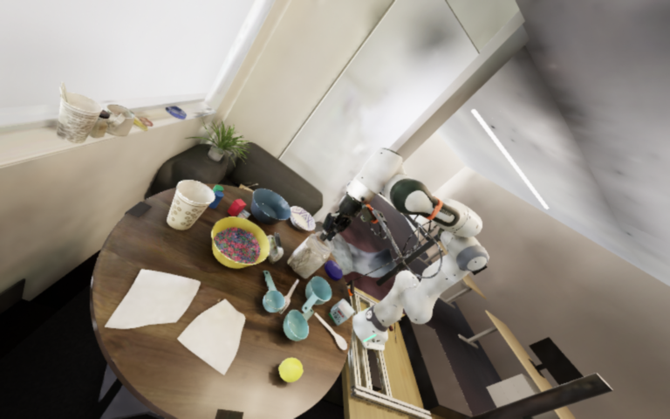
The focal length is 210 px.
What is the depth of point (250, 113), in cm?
196.8
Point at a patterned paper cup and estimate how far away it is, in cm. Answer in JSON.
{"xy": [188, 204], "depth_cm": 52.8}
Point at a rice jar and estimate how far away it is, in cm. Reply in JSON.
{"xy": [303, 264], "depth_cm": 74.6}
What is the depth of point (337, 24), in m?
1.659
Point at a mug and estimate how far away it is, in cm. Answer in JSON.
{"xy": [119, 120], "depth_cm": 82.5}
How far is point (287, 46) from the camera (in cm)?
172.2
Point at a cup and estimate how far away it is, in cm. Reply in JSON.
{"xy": [74, 120], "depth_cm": 69.1}
